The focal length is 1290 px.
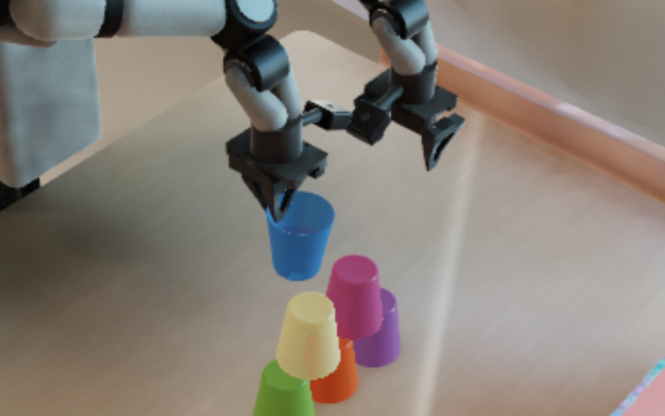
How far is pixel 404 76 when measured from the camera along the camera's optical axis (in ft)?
5.163

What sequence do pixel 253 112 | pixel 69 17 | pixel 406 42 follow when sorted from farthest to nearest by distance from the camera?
1. pixel 406 42
2. pixel 253 112
3. pixel 69 17

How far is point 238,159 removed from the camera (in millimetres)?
1442

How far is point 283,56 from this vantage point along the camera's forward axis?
1383 millimetres

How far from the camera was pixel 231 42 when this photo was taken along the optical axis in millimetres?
1363

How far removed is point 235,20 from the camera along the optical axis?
4.368 feet

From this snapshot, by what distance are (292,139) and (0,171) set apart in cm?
49.5

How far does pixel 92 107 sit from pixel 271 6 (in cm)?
48.1

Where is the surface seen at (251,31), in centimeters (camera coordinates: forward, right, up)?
(133.9, -8.4, 18.3)

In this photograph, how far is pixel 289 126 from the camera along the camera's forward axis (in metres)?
1.398

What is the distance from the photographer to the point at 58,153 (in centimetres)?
173.7

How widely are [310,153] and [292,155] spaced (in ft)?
0.082

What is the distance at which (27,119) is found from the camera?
165.9cm

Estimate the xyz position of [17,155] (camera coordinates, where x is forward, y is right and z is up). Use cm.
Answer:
(167.6, -41.3, 6.9)

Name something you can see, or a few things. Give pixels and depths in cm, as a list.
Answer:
- yellow plastic cup (296, 350): 151.7 cm
- magenta plastic cup (357, 303): 156.0 cm
- blue plastic cup (298, 263): 147.8 cm
- green plastic cup (292, 398): 153.1 cm

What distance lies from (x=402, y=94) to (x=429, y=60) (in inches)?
2.08

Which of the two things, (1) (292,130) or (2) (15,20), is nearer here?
(2) (15,20)

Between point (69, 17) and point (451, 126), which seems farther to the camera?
point (451, 126)
